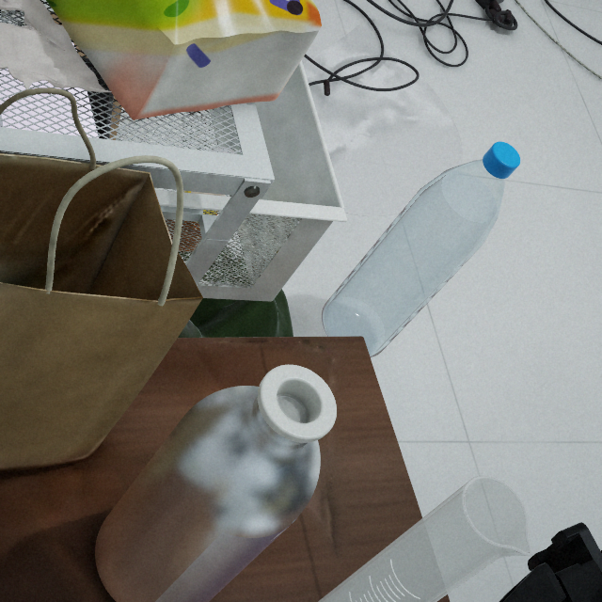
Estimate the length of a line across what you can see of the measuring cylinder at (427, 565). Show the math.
Actual size ≈ 3.2 cm
Edge pixels: (409, 528), (443, 597)
Apparent size = √((443 − 409)² + (597 − 528)²) = 77 px
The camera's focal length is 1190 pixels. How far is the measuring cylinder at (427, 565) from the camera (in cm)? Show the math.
Depth = focal length × actual size / apparent size = 1190 × 3.2 / 77 = 49.5 cm
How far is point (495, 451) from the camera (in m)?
1.383
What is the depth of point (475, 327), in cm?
148.1
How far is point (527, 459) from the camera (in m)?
1.398
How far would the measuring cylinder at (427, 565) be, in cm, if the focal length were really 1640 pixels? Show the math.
Depth = focal length × actual size / apparent size = 1640 × 3.2 / 77 = 68.2 cm
